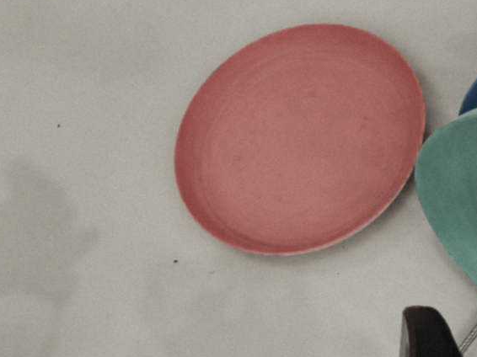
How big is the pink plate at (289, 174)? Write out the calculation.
Actual size ~ 20.2 cm
Opposite edges: (207, 232), (393, 46)
Size in pixels = sqrt((393 - 207)**2 + (232 - 46)**2) = 263 px
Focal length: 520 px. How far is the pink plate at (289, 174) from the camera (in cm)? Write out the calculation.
Depth = focal length * actual size / size in pixels = 520 * 20.2 / 263 = 39.9 cm
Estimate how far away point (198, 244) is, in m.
0.419
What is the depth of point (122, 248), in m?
0.441
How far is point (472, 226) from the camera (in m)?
0.305
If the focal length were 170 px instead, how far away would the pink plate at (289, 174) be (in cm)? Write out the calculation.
Depth = focal length * actual size / size in pixels = 170 * 20.2 / 263 = 13.1 cm
